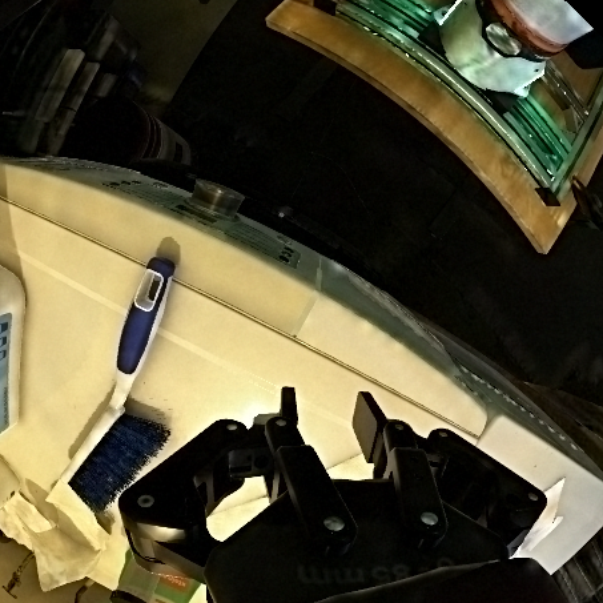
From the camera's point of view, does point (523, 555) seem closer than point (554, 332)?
Yes

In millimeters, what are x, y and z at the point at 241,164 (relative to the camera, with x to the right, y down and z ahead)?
(-220, -548, 1170)

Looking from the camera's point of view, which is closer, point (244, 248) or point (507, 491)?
point (507, 491)

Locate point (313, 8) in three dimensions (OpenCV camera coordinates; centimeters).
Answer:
(4.1, -49.0, 37.6)

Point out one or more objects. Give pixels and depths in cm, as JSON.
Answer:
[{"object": "crumpled paper towel", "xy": [73, 559], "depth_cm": 26.6}, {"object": "appliance panel", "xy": [433, 382], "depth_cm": 25.3}]

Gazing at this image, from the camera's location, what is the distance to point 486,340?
4.273 feet

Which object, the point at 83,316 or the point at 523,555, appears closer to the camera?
the point at 83,316

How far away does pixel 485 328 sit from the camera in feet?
4.238

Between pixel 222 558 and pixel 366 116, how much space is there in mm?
1377

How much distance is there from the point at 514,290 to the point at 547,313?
267 millimetres

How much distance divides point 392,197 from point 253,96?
683 mm

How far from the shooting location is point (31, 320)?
0.801ft

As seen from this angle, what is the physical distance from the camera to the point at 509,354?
131.5cm

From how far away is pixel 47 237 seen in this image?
0.742ft

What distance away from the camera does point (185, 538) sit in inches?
2.29

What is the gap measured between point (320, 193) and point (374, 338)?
3.441ft

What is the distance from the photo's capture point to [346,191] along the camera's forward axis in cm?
119.2

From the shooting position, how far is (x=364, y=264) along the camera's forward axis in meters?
0.446
